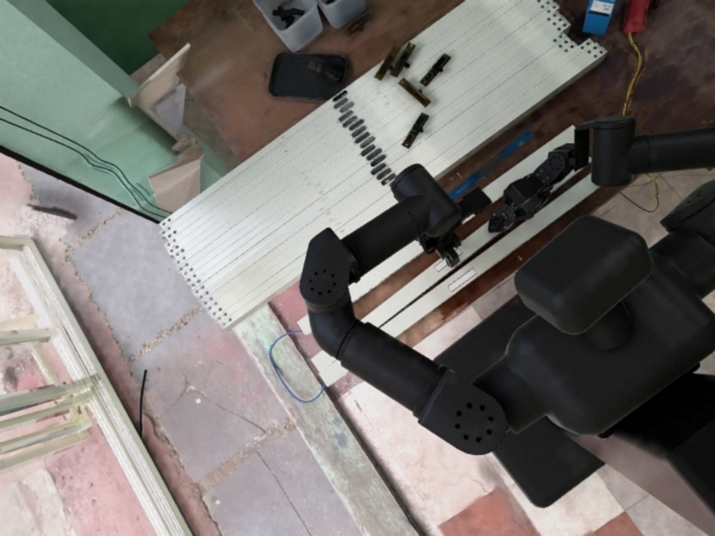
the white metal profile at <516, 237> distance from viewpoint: 1.2 m.
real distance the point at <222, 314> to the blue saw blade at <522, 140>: 0.9 m.
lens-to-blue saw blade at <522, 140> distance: 1.3 m.
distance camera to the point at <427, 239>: 1.0 m.
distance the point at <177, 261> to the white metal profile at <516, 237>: 0.9 m.
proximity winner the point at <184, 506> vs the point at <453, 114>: The point at <453, 114>.
